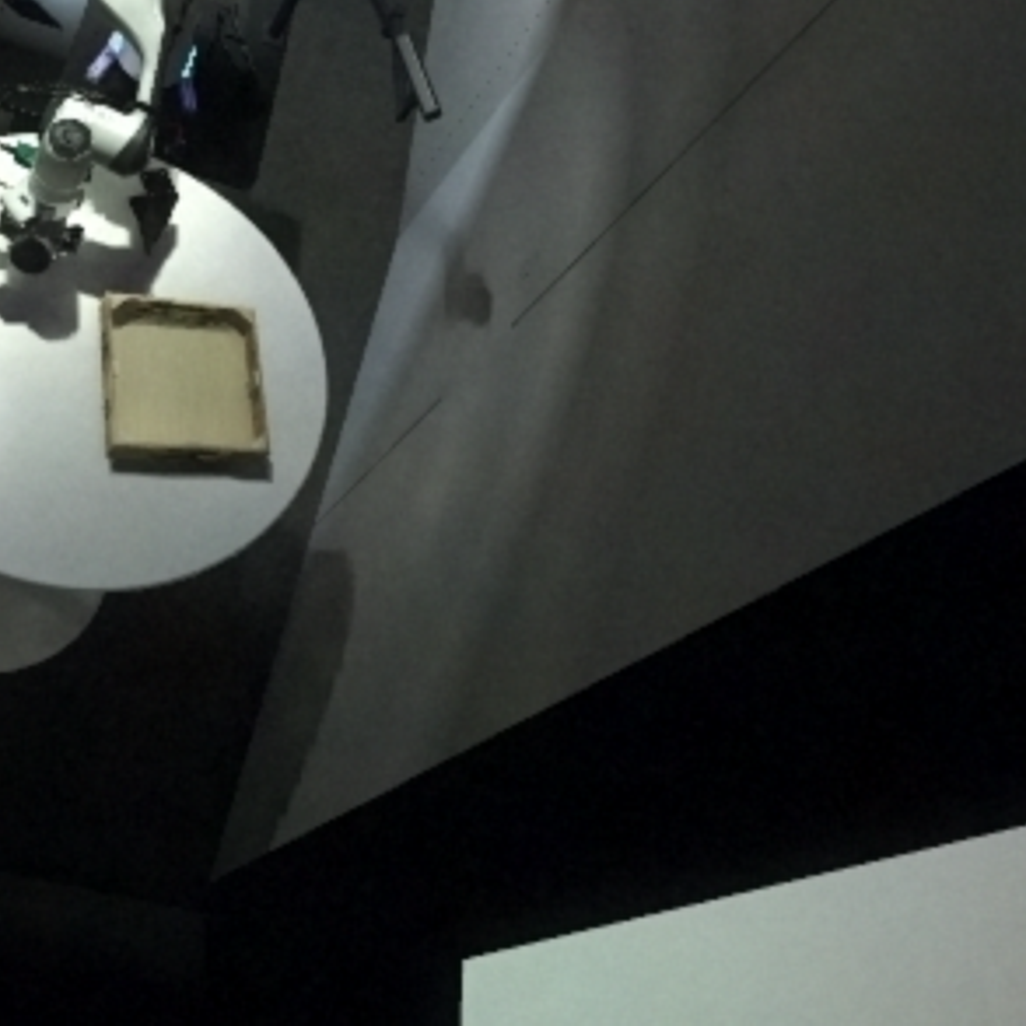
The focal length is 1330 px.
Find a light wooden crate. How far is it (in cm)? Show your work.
Location: (201, 348)
Opposite edges: (102, 374), (262, 381)
Span in pixels = √((262 − 102)² + (381 − 374)²) = 160 px
Real span ≈ 29.3 cm
Depth = focal length × real span ÷ span in pixels = 1330 × 29.3 ÷ 160 = 243.6 cm
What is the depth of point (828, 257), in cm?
162.9
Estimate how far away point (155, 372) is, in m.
2.40
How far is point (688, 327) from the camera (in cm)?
192.1
